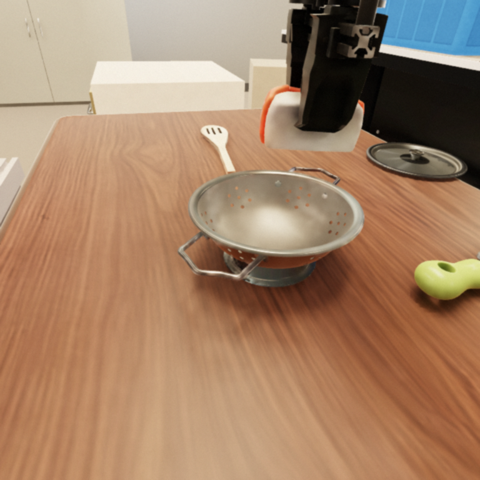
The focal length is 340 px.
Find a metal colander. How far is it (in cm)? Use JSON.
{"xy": [284, 238], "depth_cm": 21.5}
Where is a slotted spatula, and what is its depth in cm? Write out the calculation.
Location: (435, 275)
Edges: (446, 261), (448, 299)
Span in the image = sqrt((448 - 446)^2 + (299 - 261)^2) = 38 px
Real span: about 2.1 cm
Distance from the camera = focal length * real span / span in the image = 340 * 2.1 / 38 = 18.8 cm
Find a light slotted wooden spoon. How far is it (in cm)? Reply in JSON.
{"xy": [215, 139], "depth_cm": 37.9}
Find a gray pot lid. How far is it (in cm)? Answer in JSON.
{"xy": [445, 167], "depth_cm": 34.4}
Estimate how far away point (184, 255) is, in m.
0.153
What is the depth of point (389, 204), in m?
0.277
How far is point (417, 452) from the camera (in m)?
0.121
